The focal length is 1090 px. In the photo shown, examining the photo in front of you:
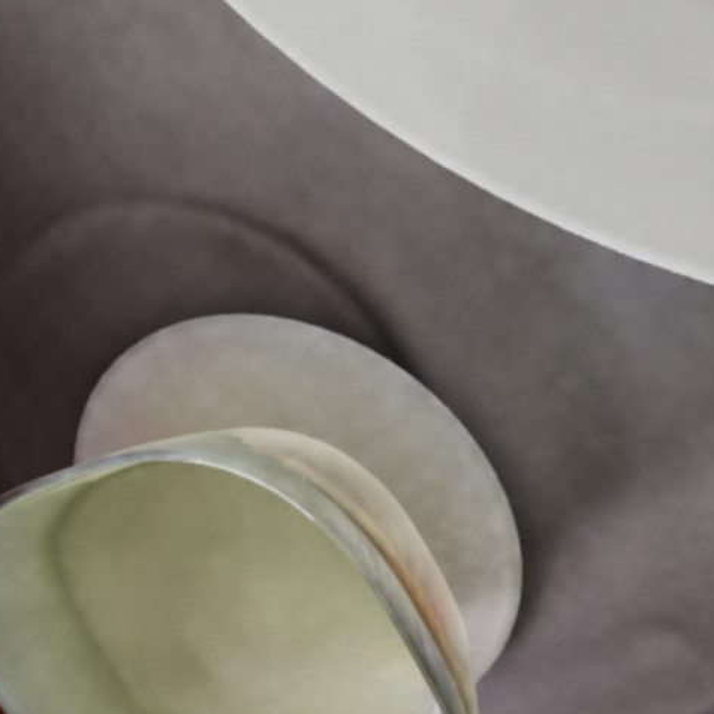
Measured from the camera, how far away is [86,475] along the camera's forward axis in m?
0.281

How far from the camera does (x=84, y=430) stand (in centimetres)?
35.6

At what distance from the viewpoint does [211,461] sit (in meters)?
0.251

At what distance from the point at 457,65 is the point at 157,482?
20.5 centimetres

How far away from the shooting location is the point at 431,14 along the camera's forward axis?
0.381ft

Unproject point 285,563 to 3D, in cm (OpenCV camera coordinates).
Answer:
(-1.8, 5.5, 29.6)

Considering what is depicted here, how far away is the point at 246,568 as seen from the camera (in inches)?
11.88

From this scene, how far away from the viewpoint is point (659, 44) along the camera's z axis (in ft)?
0.362

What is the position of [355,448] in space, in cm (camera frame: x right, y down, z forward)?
(0.0, 2.7, 32.0)

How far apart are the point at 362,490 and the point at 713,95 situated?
0.567 feet

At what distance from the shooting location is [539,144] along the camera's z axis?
11.6cm

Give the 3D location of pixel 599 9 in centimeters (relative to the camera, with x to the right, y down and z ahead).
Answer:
(2.5, -3.6, 11.1)

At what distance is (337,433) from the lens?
0.320 metres

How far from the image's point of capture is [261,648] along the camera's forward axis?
0.313 meters
